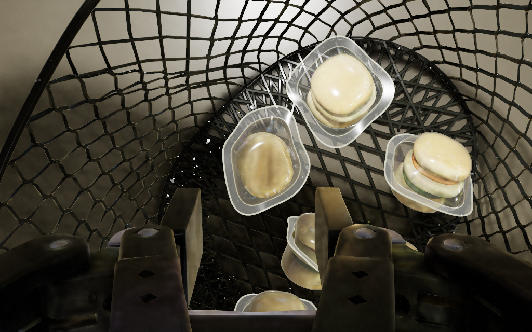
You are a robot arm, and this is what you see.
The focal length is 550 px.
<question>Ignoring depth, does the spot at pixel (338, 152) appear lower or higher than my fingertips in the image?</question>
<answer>Higher</answer>
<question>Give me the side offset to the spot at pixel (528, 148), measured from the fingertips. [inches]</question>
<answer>Right by 4.6 in</answer>
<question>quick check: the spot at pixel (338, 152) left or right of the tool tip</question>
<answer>Right</answer>
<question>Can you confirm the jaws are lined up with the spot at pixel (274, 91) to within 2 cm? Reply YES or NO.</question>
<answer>NO</answer>
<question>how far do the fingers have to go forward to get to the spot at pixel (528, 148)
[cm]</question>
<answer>Roughly 7.1 cm</answer>
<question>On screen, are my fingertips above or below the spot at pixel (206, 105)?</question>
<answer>Below</answer>
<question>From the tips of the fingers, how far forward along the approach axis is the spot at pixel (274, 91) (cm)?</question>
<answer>Roughly 8.6 cm</answer>
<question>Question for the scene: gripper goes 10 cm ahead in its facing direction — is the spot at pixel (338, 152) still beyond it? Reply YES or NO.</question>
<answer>NO</answer>
